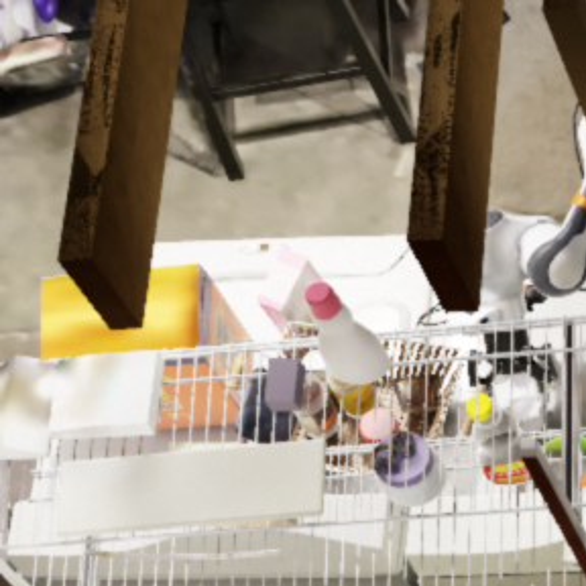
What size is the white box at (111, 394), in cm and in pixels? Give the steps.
True span: about 16.3 cm
Edges: (53, 397), (160, 392)
Span in pixels = sqrt((160 - 53)^2 + (397 - 392)^2) = 107 px
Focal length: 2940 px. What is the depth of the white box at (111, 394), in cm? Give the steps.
Distance from the camera = focal length * true span / span in pixels = 2940 * 16.3 / 107 = 447.9 cm
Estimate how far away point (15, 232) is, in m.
6.477
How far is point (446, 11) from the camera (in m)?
3.432
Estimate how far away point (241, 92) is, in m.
6.206
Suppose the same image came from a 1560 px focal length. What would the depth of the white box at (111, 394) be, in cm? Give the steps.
Distance from the camera = focal length * true span / span in pixels = 1560 * 16.3 / 107 = 237.6 cm
